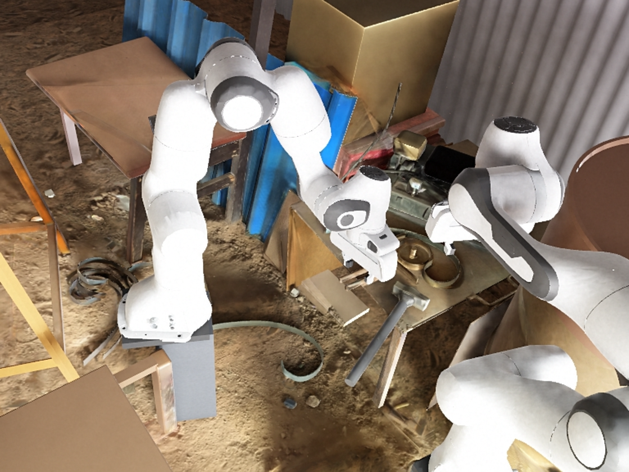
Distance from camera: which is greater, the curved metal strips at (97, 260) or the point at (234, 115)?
I'd go with the curved metal strips at (97, 260).
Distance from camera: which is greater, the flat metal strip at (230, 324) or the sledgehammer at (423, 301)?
I'd go with the flat metal strip.
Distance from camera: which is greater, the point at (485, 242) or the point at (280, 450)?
I'd go with the point at (280, 450).
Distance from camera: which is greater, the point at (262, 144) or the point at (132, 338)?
I'd go with the point at (262, 144).
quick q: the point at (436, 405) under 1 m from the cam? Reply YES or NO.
NO
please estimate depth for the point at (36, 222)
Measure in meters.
It's 2.11 m away.
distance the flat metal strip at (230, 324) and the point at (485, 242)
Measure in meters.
I get 1.23 m.
